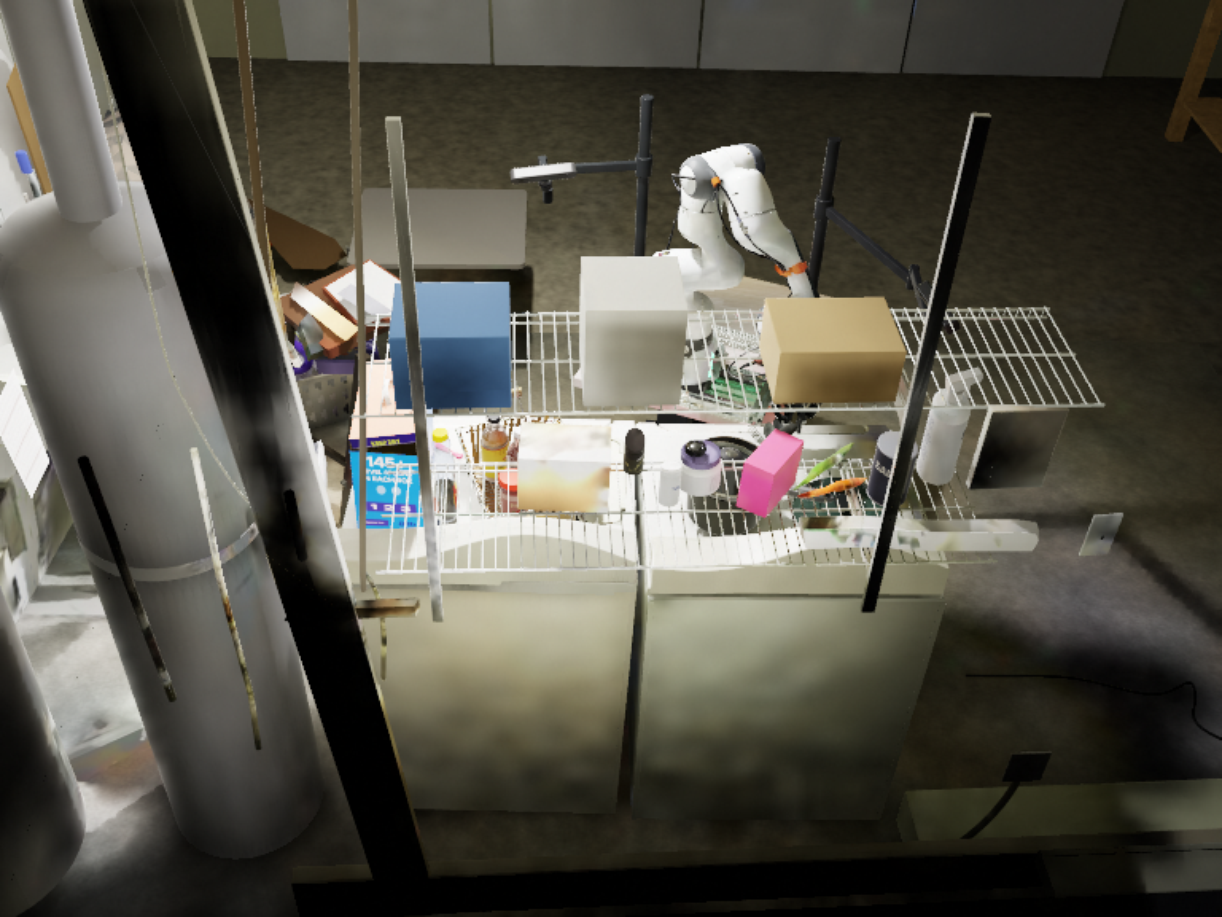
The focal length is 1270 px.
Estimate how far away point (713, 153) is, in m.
3.065
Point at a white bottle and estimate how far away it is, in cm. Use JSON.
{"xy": [937, 472], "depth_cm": 266.1}
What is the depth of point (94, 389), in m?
2.311
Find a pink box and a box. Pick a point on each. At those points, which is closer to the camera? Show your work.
Pink box: at (762, 473), depth ≈ 251.5 cm
Box: at (651, 341), depth ≈ 213.2 cm
Comparison: 213.2 < 251.5
Answer: box
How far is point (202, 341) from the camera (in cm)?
204.0
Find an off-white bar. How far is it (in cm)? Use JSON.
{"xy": [992, 532], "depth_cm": 253.2}
